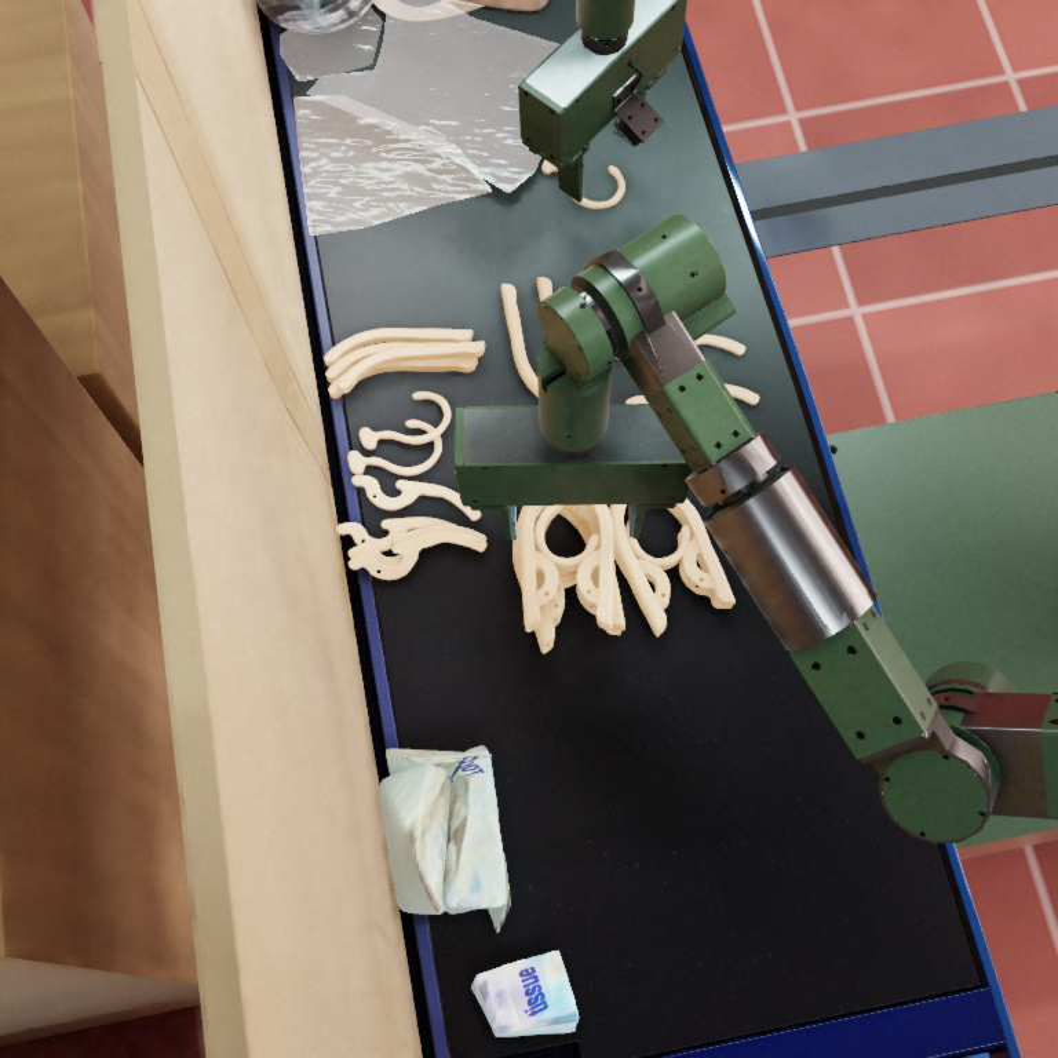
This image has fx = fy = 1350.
Operator: distance from the light blue tissue pack at (423, 836) to the small tissue packet at (520, 989)? Tell me briefly.
Robot: Close to 12.9 cm.
Operator: Depth of the clear plastic bag at (383, 143) from the viewer? Tell me briefly.
Robot: Approximately 123.8 cm.
Operator: Which one is more distant from the lens: the curved cream bar at (345, 382) or the light blue tissue pack at (423, 836)? Tell me briefly.
Robot: The curved cream bar, it's more distant.
